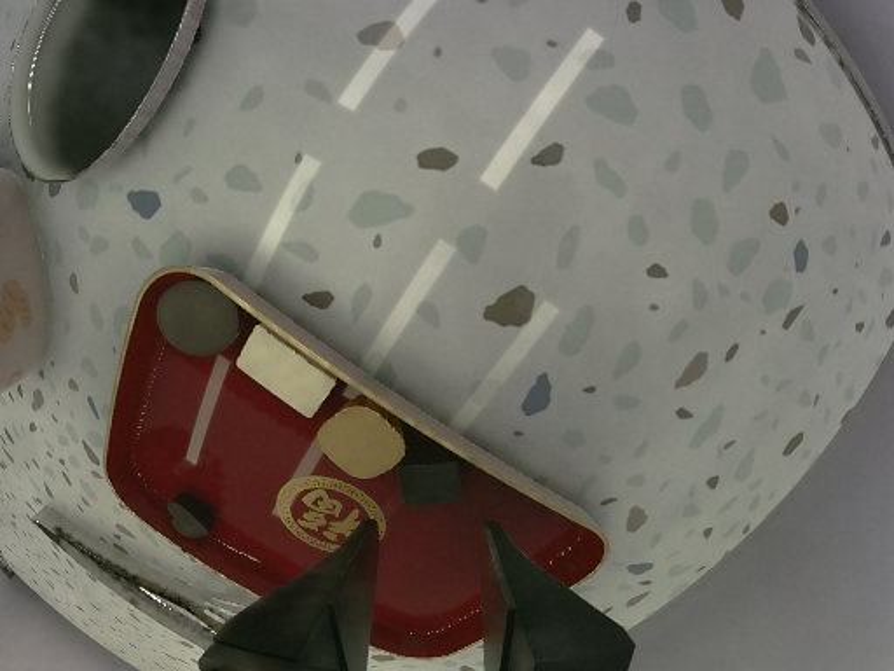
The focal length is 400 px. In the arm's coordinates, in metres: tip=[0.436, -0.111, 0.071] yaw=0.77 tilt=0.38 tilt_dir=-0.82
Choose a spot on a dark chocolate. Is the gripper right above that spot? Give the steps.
Dark chocolate: pixel (418, 472)
Spot straight below the gripper: (434, 494)
Offset right in the picture ≈ -0.005 m
Offset up in the picture ≈ 0.025 m
Picture right, in the arm's axes = (cos(yaw), sin(yaw)) = (cos(0.77), sin(0.77)) = (0.718, 0.696)
Picture up, in the arm's axes = (-sin(yaw), cos(yaw)) = (-0.696, 0.718)
Move = offset right × picture right + offset up × picture up = -0.005 × (0.718, 0.696) + 0.025 × (-0.696, 0.718) = (-0.021, 0.014) m
Goal = tip + move = (0.436, -0.111) + (-0.021, 0.014) = (0.415, -0.097) m
Distance to move = √((-0.021)² + 0.014²) = 0.025 m
Lined up (within 0.02 m)? 0.025 ≥ 0.02, so no
